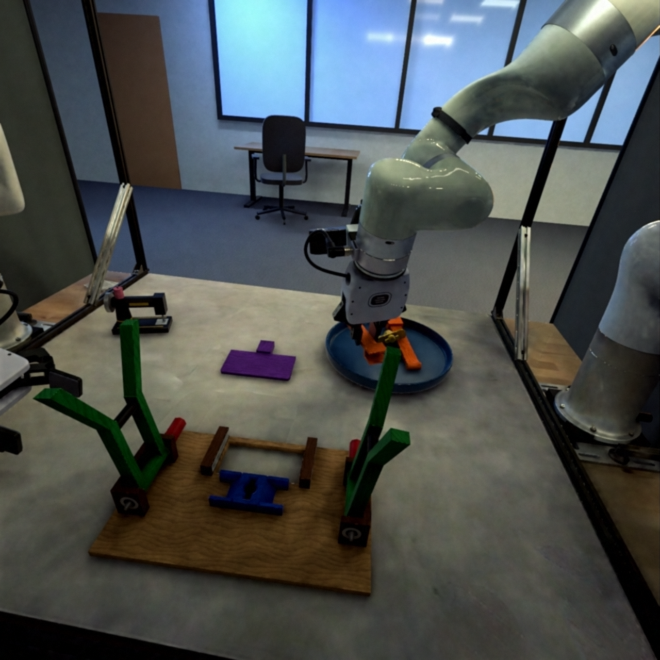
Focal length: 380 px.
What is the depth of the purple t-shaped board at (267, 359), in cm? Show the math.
Actual span ≈ 12.9 cm
Edges: (227, 355), (294, 362)
Apparent span = sqrt((294 - 227)^2 + (362 - 355)^2) = 67 px
Depth = focal length * actual span / apparent span = 380 * 12.9 / 67 = 73.2 cm
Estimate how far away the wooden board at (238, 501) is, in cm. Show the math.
Actual span ≈ 29.1 cm
Edges: (115, 484), (371, 521)
Apparent span = sqrt((371 - 115)^2 + (521 - 484)^2) = 259 px
Depth = focal length * actual span / apparent span = 380 * 29.1 / 259 = 42.7 cm
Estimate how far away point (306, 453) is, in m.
0.51
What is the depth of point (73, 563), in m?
0.40
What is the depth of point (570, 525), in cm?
46.9
